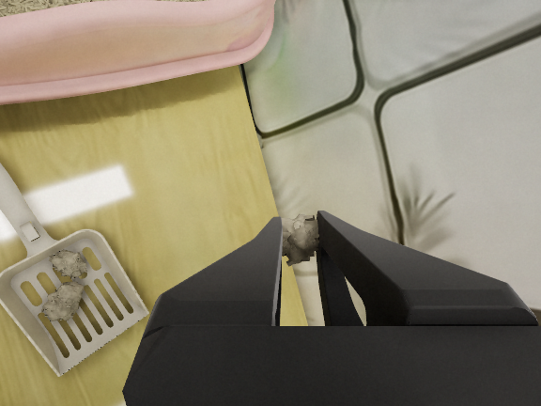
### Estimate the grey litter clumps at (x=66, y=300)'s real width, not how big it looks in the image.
Looks like 29 millimetres.

